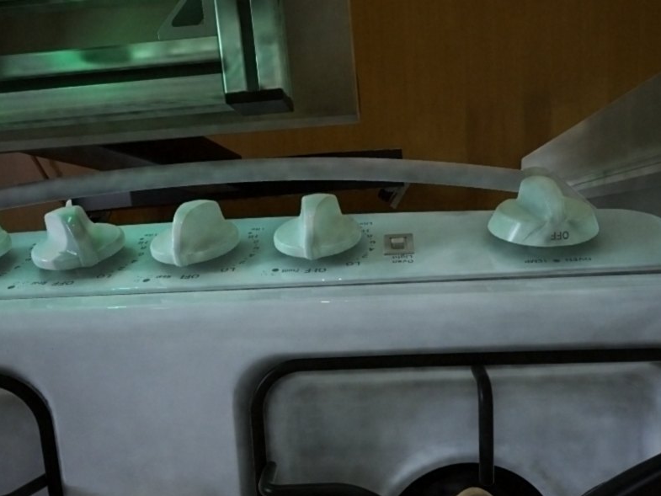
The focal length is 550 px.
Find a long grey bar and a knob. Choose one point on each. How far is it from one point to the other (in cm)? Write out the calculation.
Long grey bar: at (175, 178), depth ≈ 42.1 cm
Knob: at (193, 228), depth ≈ 30.8 cm
Difference across the image ≈ 7.8 cm
Depth difference = 42.1 − 30.8 = 11.3 cm
Distance = √(difference across the image² + depth difference²) = √(7.8² + 11.3²) = 13.7 cm
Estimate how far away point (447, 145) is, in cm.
115.0
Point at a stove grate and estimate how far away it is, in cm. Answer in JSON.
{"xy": [311, 364], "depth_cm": 27.4}
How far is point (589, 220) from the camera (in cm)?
30.0
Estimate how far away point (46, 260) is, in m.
0.31
